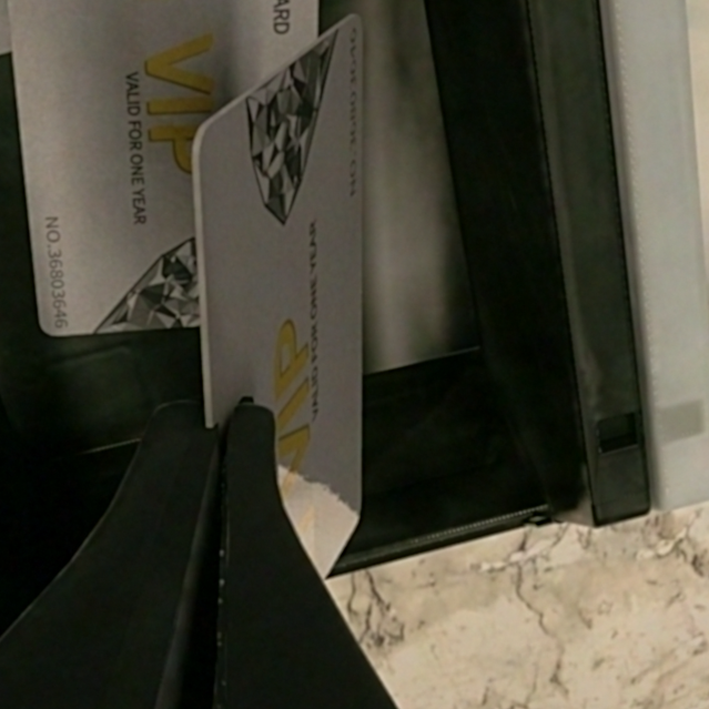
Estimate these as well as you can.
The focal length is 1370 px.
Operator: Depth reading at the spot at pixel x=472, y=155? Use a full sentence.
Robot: In this image, the depth of the spot at pixel x=472, y=155 is roughly 0.240 m.
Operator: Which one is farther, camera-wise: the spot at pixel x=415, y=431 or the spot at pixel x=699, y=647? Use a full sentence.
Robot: Of the spot at pixel x=415, y=431 and the spot at pixel x=699, y=647, the one with the larger depth is the spot at pixel x=699, y=647.
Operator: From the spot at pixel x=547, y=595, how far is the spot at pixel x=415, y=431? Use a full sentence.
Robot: Between the spot at pixel x=547, y=595 and the spot at pixel x=415, y=431, the distance is 0.075 m.
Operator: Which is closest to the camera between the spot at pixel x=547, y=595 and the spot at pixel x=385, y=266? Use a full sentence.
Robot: Comparing the spot at pixel x=547, y=595 and the spot at pixel x=385, y=266, the smaller distance from the camera belongs to the spot at pixel x=385, y=266.
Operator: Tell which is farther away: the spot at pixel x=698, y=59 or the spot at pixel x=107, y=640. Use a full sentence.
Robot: When the spot at pixel x=698, y=59 and the spot at pixel x=107, y=640 are compared by camera distance, the farther is the spot at pixel x=698, y=59.
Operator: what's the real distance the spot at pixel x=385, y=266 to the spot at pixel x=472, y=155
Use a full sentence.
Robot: The distance separating the spot at pixel x=385, y=266 and the spot at pixel x=472, y=155 is roughly 0.043 m.
